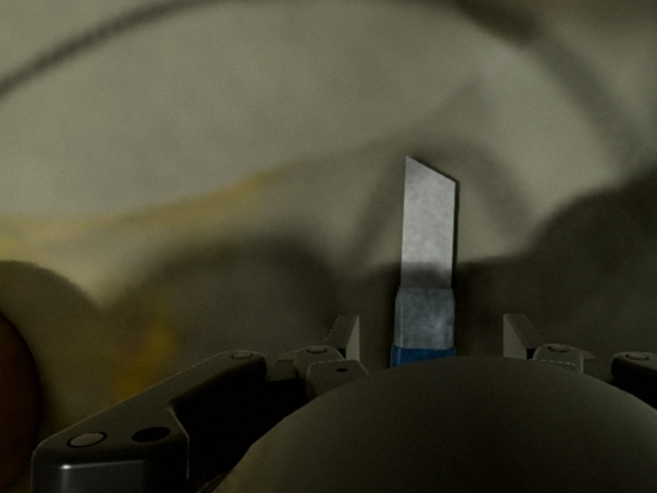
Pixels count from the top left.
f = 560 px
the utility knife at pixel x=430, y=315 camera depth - 19.9 cm
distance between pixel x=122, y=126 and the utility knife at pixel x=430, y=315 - 13.0 cm
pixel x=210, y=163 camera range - 21.1 cm
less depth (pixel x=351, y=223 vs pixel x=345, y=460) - Pixel x=345, y=460
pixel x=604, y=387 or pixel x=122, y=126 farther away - Pixel x=122, y=126
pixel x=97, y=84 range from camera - 21.3 cm
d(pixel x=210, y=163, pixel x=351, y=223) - 5.6 cm
